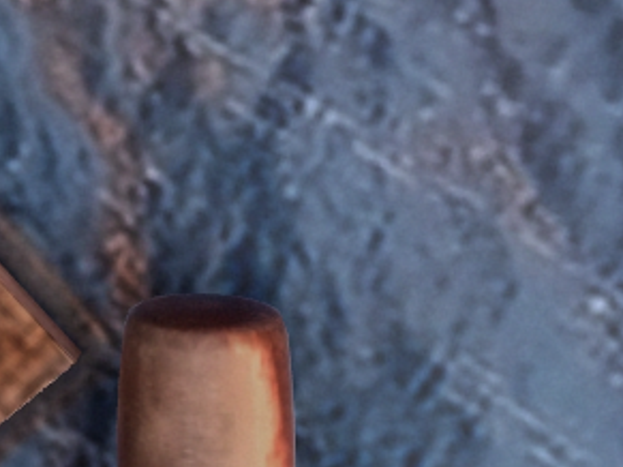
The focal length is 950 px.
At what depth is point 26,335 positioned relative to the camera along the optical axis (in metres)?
0.168

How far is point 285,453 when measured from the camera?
166 millimetres

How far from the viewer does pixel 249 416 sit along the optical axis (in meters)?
0.159

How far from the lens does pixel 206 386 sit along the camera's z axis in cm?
15.7

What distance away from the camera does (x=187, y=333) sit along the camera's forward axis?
0.157 meters
